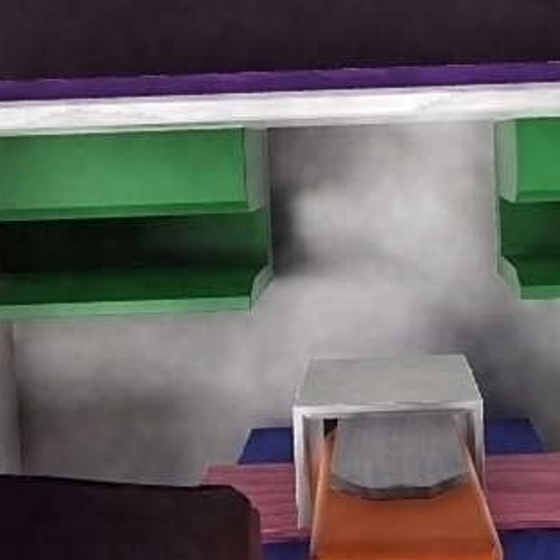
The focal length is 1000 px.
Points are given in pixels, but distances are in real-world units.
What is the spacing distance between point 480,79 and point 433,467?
6.1 centimetres

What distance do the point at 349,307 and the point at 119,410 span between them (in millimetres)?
54

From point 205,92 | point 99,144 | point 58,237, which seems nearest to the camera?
point 205,92

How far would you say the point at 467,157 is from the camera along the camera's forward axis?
209 mm

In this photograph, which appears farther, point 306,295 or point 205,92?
point 306,295

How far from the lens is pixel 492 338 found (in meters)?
0.214

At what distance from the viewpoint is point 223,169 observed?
178mm

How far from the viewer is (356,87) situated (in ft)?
0.512

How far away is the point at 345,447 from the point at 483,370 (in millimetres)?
81

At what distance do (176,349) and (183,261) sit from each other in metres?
0.022

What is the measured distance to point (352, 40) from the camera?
0.696 feet

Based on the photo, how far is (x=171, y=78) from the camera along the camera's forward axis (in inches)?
6.25

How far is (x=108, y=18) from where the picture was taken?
0.711 ft

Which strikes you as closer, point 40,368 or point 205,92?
point 205,92

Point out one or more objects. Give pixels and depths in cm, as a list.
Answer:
- orange block [413, 492]: 12.6 cm

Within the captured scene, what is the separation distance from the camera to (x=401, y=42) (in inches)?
8.31

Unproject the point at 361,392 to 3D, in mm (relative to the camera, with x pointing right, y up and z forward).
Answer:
(13, -18, 159)

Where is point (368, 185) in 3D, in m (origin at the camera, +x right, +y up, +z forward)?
(0.019, 0.020, 0.212)
